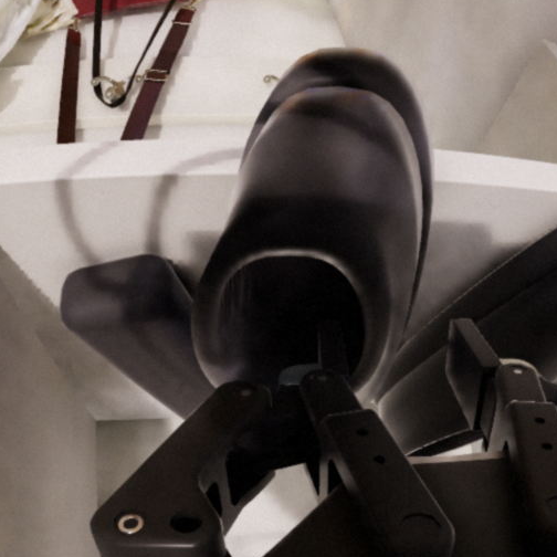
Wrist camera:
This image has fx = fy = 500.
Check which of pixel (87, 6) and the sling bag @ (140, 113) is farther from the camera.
pixel (87, 6)
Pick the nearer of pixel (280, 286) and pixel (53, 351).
pixel (280, 286)
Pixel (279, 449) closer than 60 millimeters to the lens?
nope
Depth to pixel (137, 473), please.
88 millimeters
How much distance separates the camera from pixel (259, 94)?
637 millimeters
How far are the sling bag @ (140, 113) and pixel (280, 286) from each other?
444 millimeters
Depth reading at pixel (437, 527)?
67 millimeters
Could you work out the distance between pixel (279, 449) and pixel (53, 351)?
210 millimeters
